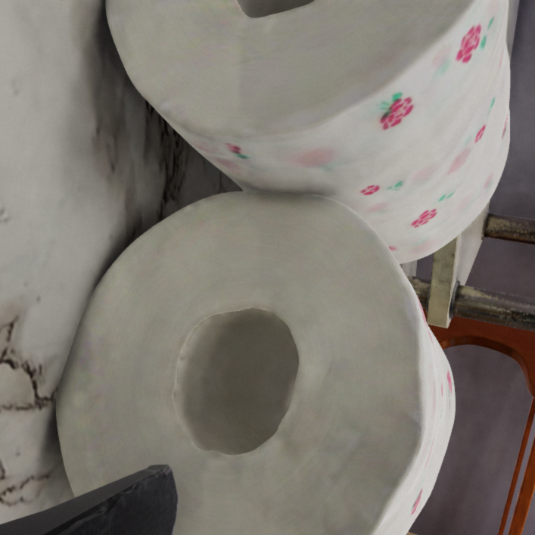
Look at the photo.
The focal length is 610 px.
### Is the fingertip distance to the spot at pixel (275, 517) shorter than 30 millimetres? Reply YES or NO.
NO

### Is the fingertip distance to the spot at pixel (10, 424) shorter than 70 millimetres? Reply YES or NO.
NO

